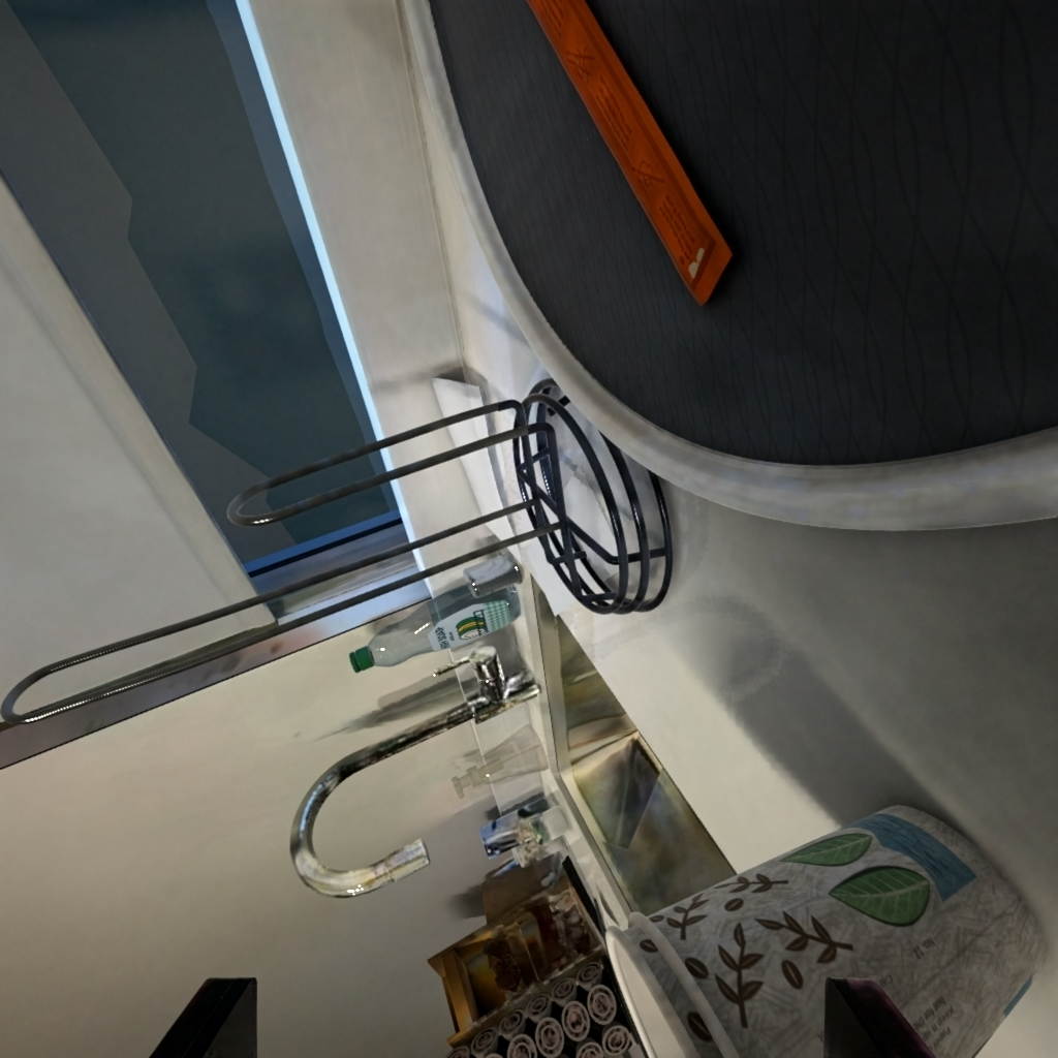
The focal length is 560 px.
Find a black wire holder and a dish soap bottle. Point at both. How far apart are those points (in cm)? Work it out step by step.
Black wire holder: pixel (555, 473), depth ≈ 32.6 cm
Dish soap bottle: pixel (465, 613), depth ≈ 71.1 cm
Offset across the image ≈ 17.0 cm
Depth offset = 71.1 − 32.6 = 38.5 cm
Total distance = √(offset across the image² + depth offset²) = √(17.0² + 38.5²) = 42.1 cm
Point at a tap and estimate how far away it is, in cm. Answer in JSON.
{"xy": [485, 658], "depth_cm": 78.3}
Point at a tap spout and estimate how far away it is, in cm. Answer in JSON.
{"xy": [347, 887], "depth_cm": 63.5}
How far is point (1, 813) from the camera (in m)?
0.673
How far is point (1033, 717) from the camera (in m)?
0.157
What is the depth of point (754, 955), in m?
0.168
